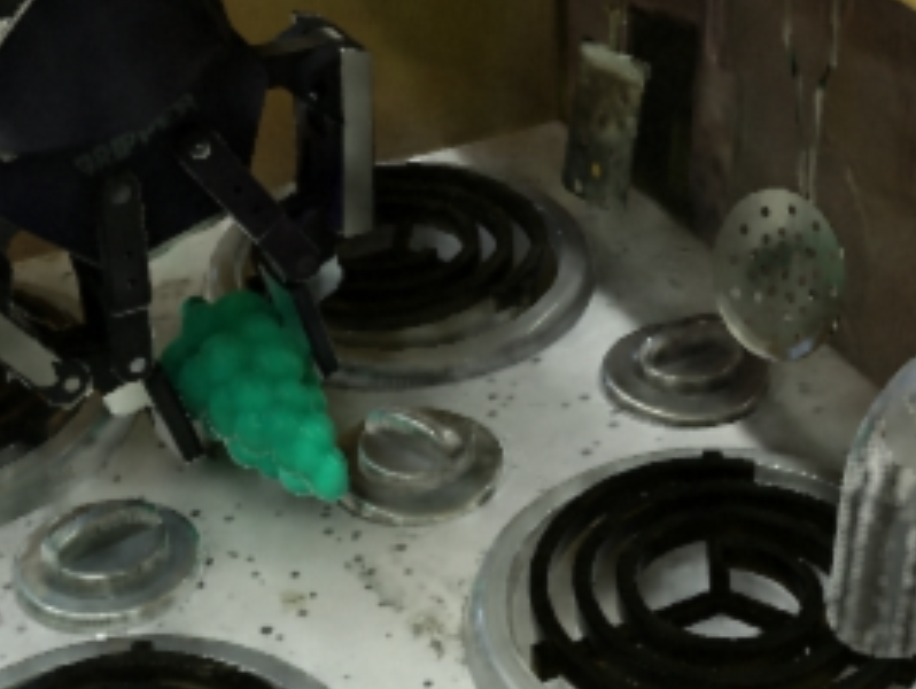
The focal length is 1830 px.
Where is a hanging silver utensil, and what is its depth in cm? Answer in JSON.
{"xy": [821, 308], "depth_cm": 48.6}
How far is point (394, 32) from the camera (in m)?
0.683
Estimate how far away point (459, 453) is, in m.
0.536
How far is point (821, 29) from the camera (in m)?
0.553
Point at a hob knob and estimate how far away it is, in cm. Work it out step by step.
Position in the image: (442, 456)
Edge pixels: (358, 447), (475, 447)
Span in pixels = 475 − 358 = 117 px
True span ≈ 3.5 cm
Depth = focal length × true span / span in pixels = 1830 × 3.5 / 117 = 54.7 cm
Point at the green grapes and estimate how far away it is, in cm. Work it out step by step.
Position in the image: (235, 360)
Edge pixels: (206, 430), (313, 370)
Span in pixels = √((313 − 206)² + (430 − 370)²) = 123 px
True span ≈ 3.6 cm
Depth = focal length × true span / span in pixels = 1830 × 3.6 / 123 = 53.6 cm
